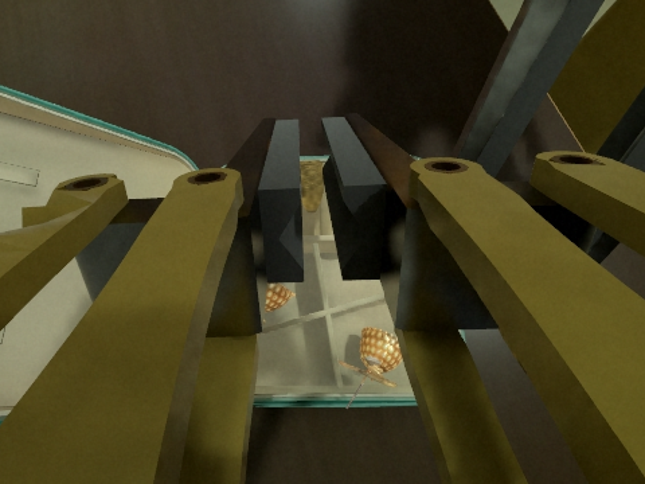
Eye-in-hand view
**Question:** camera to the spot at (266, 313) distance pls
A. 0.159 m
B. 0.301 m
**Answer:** A

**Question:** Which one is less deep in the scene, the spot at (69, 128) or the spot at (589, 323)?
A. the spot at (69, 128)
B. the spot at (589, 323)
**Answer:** B

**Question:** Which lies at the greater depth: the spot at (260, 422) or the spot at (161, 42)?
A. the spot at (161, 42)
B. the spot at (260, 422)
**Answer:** A

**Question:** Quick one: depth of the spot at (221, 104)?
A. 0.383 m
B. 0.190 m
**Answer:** B

